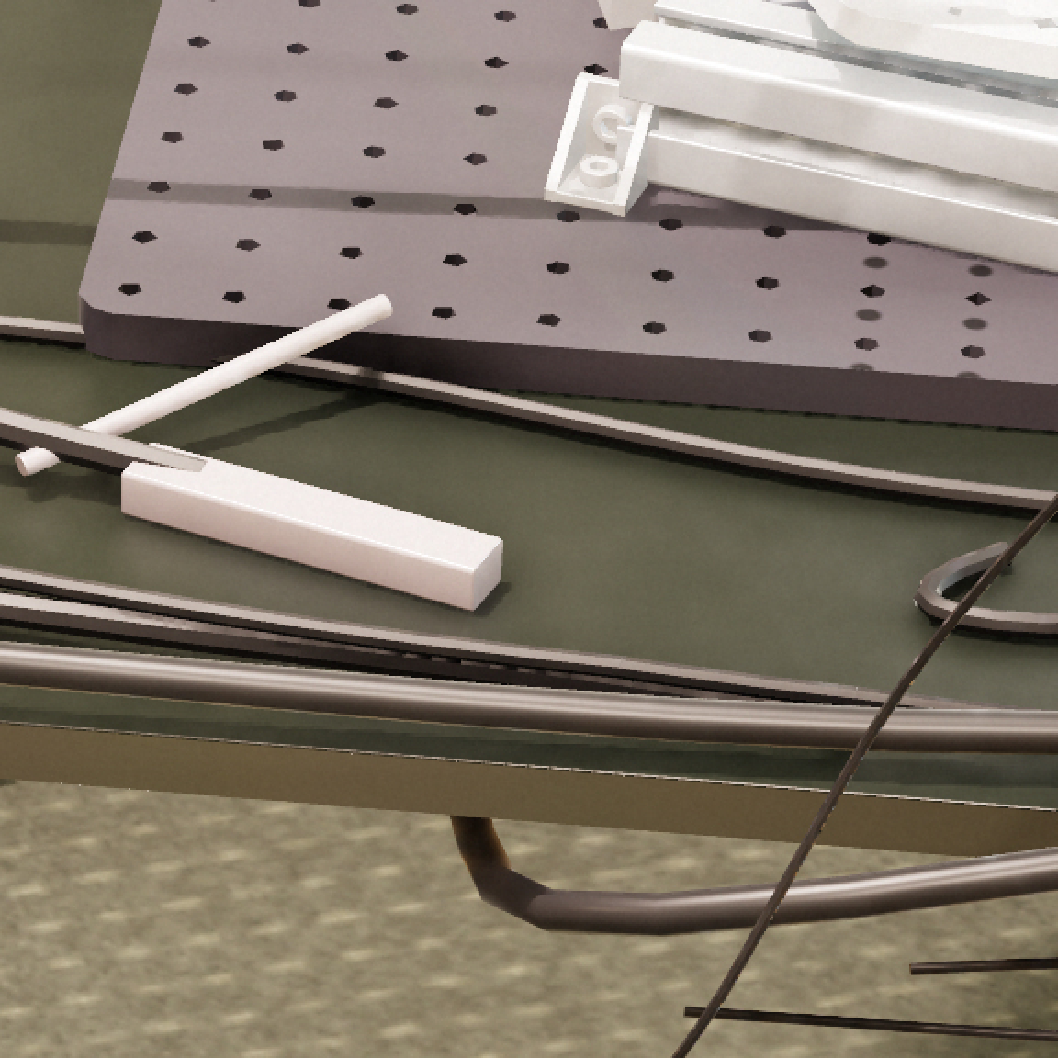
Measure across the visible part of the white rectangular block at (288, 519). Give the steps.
Real size ≈ 9.4 cm
Edge pixels: (123, 474), (501, 578)
Apparent size = √((501 - 123)² + (578 - 474)²) = 392 px
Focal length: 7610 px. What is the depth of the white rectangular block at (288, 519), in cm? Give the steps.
Distance from the camera = focal length × real size / apparent size = 7610 × 9.4 / 392 = 182.5 cm
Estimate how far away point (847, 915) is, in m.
1.683
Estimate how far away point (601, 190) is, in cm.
188.5
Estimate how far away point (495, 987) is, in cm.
288.2
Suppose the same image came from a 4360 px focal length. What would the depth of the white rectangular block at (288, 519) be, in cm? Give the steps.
Distance from the camera = focal length × real size / apparent size = 4360 × 9.4 / 392 = 104.6 cm
